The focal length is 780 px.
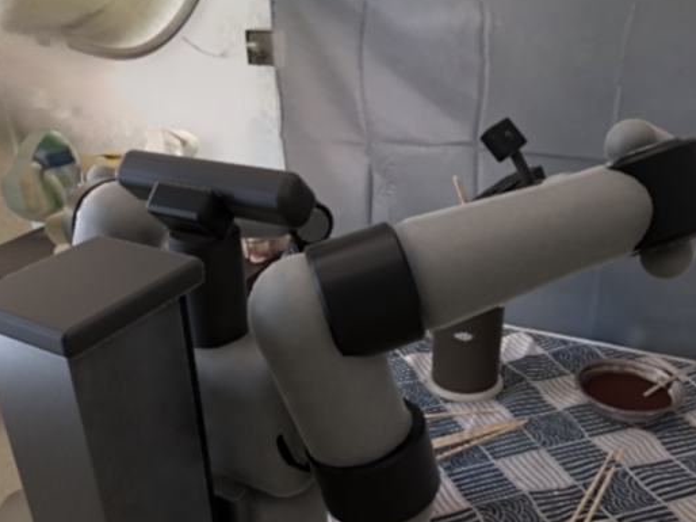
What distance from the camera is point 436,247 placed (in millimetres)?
512

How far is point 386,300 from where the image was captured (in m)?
0.50

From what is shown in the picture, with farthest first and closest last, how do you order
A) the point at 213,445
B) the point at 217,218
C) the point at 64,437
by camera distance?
the point at 213,445 → the point at 217,218 → the point at 64,437

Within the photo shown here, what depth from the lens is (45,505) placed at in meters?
0.54

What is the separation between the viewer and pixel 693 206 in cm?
54.9

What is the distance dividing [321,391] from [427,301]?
93 millimetres

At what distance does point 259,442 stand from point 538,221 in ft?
0.89

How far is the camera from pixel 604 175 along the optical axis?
556 mm

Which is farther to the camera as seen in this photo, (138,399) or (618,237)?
(618,237)

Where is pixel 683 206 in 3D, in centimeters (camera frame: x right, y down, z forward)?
(22.4, -3.5, 54.8)

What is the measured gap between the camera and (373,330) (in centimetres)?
50.7

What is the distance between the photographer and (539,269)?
0.53 m

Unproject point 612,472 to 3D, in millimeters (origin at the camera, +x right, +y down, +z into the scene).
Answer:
(356, 285, 1056)

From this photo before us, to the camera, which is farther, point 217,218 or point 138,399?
point 217,218

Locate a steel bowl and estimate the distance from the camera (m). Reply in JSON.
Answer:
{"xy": [608, 381], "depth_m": 1.228}

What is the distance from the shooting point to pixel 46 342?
448 millimetres

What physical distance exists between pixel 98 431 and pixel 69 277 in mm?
108

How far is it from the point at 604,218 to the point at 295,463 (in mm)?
295
